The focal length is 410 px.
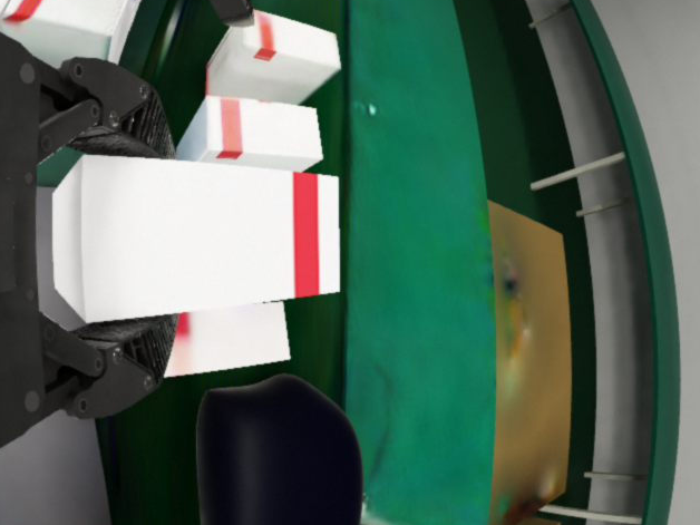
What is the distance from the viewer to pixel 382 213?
25.75 inches

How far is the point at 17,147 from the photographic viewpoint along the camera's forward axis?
5.9 cm

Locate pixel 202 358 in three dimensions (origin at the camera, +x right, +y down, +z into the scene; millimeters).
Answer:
(-125, 83, 328)

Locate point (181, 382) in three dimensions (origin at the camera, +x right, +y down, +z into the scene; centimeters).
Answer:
(-19.2, 14.0, 42.9)

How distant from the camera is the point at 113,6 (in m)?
0.30

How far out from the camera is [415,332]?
2.139 ft

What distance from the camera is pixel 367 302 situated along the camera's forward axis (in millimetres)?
603

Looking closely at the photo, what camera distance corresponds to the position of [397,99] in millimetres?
735

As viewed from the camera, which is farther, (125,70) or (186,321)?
(186,321)

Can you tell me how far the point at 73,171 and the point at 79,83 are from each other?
0.209ft

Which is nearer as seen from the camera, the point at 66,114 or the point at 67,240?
the point at 66,114

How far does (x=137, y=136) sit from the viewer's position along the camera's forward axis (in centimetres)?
13.0

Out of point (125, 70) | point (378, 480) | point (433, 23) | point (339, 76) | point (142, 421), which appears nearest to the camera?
point (125, 70)

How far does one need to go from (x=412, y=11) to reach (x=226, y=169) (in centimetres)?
90.6

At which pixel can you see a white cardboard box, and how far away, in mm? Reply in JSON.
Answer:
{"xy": [253, 253], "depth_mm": 180}

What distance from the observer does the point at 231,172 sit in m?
0.17

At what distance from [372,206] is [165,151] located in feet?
1.64

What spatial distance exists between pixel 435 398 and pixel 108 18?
0.70 metres
